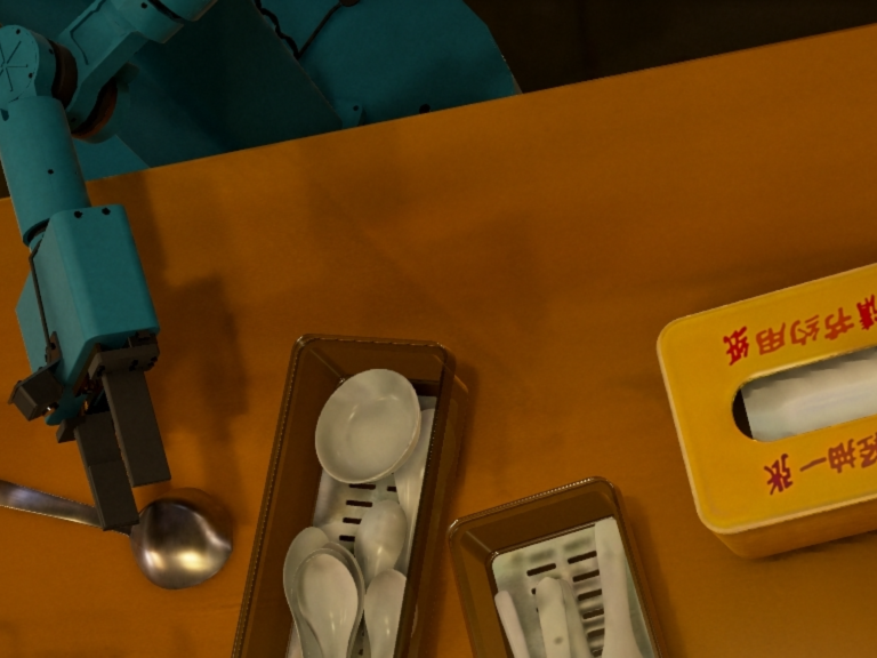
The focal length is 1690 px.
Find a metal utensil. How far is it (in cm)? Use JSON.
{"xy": [201, 544], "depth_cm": 112.3}
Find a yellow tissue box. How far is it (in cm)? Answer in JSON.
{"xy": [777, 532], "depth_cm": 94.7}
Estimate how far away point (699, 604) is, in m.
1.019
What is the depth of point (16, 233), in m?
1.285
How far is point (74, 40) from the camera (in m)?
1.140
